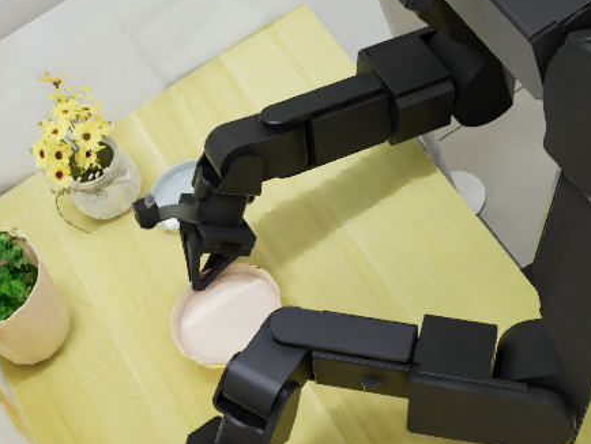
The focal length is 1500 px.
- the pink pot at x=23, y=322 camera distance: 1.78 m
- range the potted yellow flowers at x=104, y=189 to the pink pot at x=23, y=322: 0.22 m
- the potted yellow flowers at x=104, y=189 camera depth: 1.92 m
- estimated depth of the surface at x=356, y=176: 1.88 m
